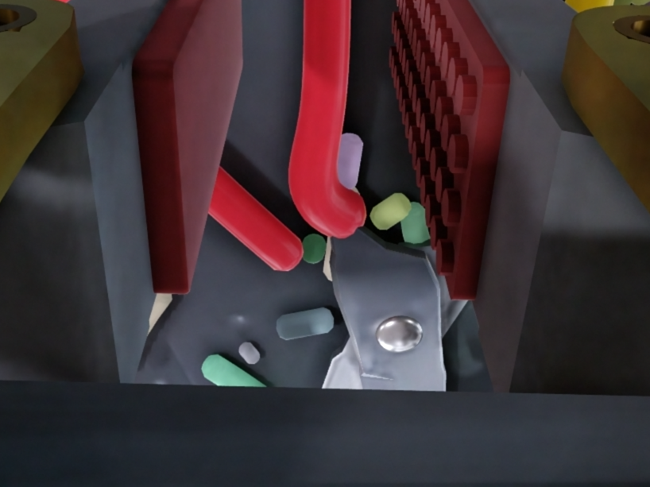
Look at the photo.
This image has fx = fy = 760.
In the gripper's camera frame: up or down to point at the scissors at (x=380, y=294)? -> down
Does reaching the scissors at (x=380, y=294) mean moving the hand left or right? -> right
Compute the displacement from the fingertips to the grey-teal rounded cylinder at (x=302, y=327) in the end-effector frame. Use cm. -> 0.2 centimeters left, then 9.0 centimeters down, then 3.7 centimeters forward
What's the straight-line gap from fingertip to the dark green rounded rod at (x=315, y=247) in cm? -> about 7.7 centimeters
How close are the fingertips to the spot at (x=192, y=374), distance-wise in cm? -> about 12.4 centimeters
